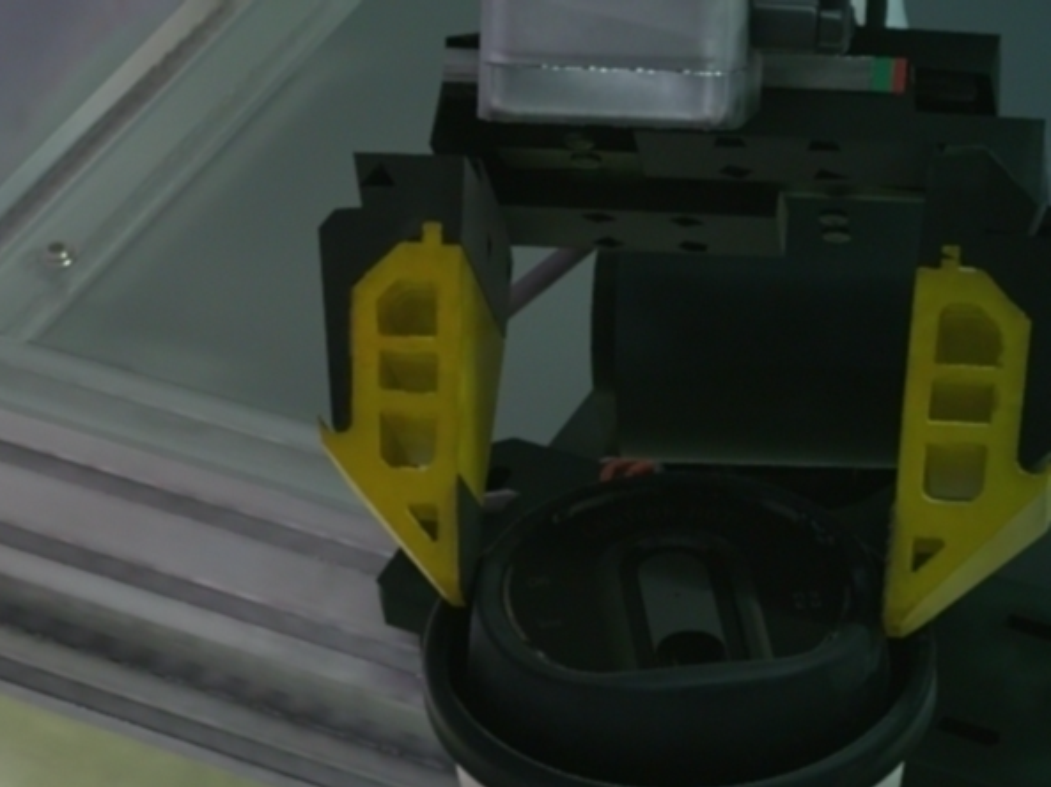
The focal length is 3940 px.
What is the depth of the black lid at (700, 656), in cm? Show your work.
Physical size ≈ 8.9 cm
Opposite edges: (422, 656), (935, 656)
Apparent size = 935 - 422 = 513 px
Depth = focal length × physical size / apparent size = 3940 × 8.9 / 513 = 68.4 cm
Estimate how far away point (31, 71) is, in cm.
121.3
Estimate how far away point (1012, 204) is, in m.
0.66
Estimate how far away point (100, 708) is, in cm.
104.1
